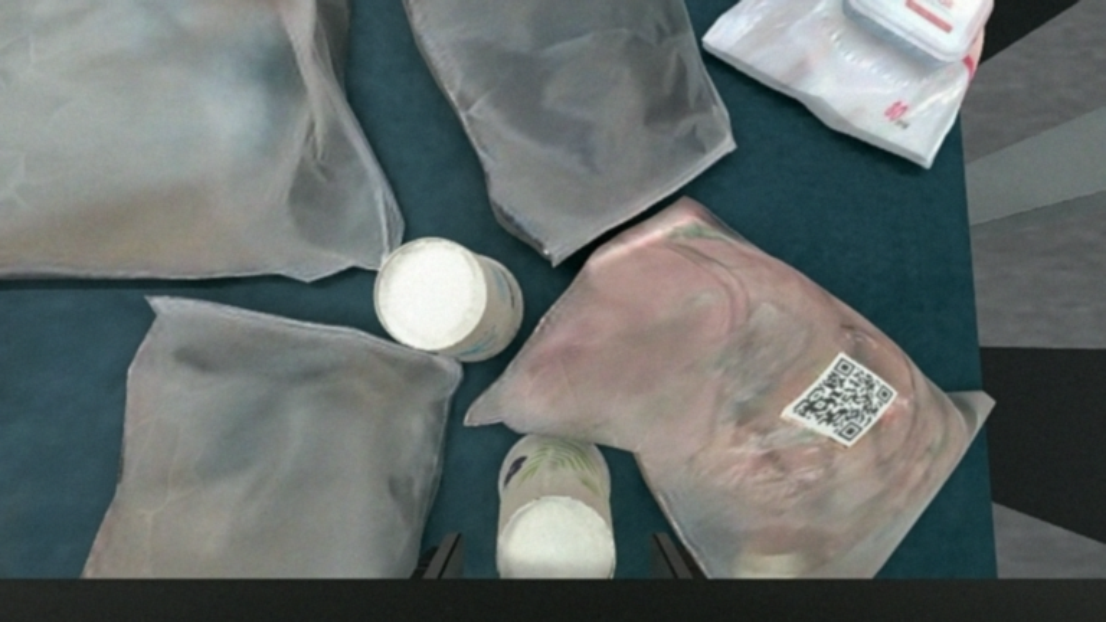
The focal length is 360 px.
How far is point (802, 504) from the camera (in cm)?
20.2
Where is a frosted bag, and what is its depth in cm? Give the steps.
Position in the image: (666, 369)
Edge pixels: (558, 298), (908, 530)
Size in pixels = sqrt((908 - 558)**2 + (530 - 298)**2) = 420 px
Actual size ~ 23.8 cm
Depth = focal length * actual size / size in pixels = 360 * 23.8 / 420 = 20.4 cm
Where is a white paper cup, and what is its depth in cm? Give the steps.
Position in the image: (464, 314)
Edge pixels: (431, 351), (466, 247)
Size in pixels = sqrt((466 - 431)**2 + (351 - 247)**2) = 110 px
Actual size ~ 5.1 cm
Depth = focal length * actual size / size in pixels = 360 * 5.1 / 110 = 16.7 cm
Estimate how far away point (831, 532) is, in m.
0.203
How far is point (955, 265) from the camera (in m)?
0.251
